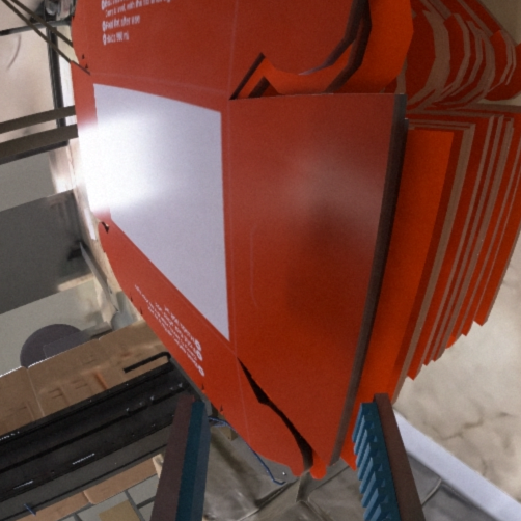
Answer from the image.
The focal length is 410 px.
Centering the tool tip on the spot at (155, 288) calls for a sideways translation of 3.0 inches to the left.
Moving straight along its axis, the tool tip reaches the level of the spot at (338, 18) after 1.3 inches.
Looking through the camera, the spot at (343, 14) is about 3.0 inches away.
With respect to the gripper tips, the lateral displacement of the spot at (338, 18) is 0.5 inches to the right.
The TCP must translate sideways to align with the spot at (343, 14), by 0.5 inches to the right.
